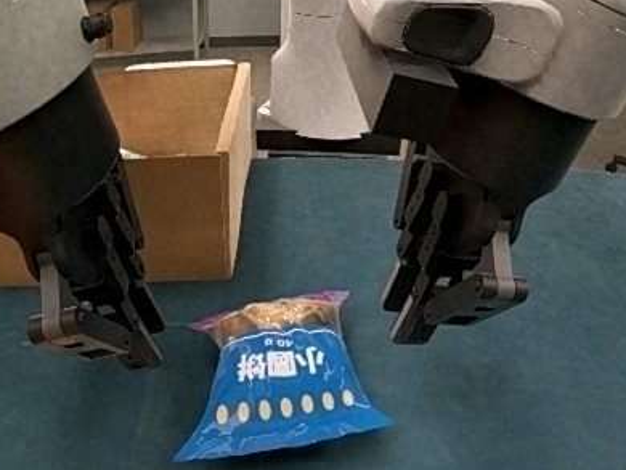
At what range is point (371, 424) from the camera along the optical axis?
1.039ft

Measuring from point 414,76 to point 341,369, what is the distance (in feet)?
0.60

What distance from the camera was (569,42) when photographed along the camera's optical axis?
0.20m

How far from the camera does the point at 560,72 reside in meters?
0.21

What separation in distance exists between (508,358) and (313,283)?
164mm

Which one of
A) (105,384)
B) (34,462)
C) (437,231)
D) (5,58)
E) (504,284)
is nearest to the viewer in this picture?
(5,58)

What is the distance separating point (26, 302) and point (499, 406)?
37.5 centimetres

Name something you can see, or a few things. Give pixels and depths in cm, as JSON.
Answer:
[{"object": "blue packet", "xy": [276, 382], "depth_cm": 31.9}]

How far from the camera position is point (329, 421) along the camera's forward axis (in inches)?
12.48

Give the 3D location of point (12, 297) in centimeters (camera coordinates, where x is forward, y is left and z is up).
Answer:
(46.7, 25.5, -4.6)

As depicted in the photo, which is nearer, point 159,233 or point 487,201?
point 487,201

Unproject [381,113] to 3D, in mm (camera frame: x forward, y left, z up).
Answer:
(209, -23, 43)

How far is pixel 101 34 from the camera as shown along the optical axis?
0.706 feet

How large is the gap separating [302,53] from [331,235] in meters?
0.24

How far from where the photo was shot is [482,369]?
1.292 ft

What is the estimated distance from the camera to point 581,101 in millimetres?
214

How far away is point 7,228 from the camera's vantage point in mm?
230

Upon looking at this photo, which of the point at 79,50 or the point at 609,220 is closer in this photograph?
the point at 79,50
